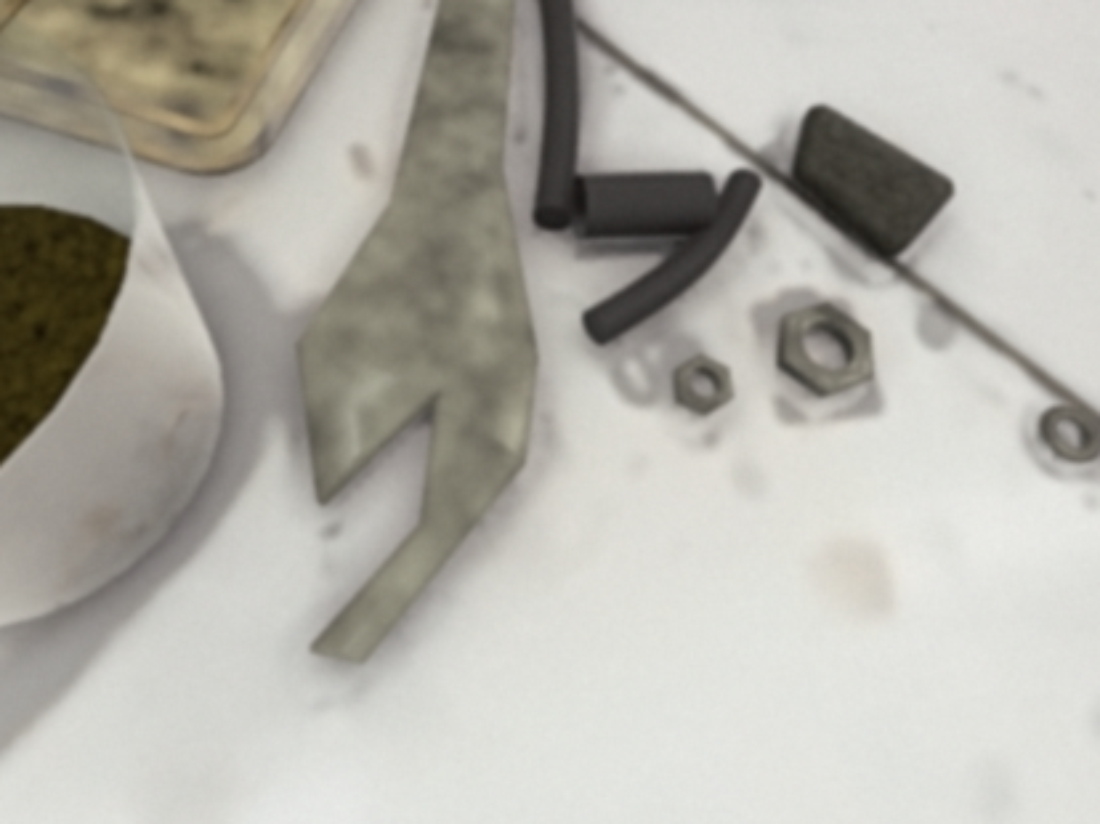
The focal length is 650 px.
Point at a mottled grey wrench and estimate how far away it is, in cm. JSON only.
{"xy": [439, 248], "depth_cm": 14.5}
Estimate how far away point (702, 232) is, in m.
0.153
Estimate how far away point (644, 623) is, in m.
0.126
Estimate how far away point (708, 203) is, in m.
0.150
